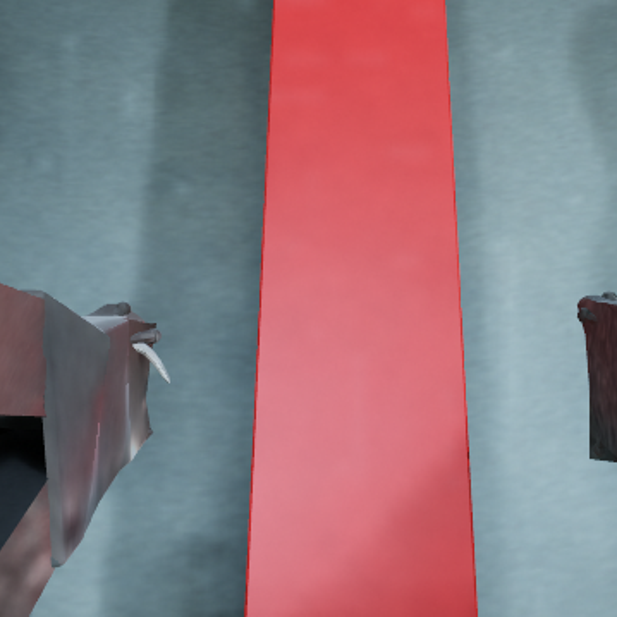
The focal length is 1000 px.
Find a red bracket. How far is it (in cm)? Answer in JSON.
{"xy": [394, 538], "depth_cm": 11.5}
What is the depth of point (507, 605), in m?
0.145
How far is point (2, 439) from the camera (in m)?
0.097
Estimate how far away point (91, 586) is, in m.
0.146
